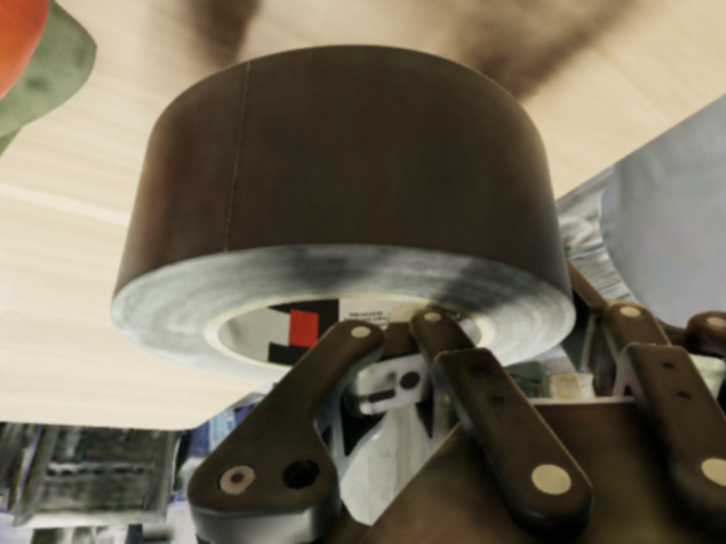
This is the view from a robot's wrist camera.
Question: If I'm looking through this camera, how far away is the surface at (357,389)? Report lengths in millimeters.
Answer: 120 mm

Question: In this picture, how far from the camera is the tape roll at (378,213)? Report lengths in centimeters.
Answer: 9 cm

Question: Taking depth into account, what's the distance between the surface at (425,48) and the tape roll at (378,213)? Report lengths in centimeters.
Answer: 11 cm

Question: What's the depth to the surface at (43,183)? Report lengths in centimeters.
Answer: 25 cm

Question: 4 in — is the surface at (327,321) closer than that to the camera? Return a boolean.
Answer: False

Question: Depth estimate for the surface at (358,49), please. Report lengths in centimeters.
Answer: 11 cm

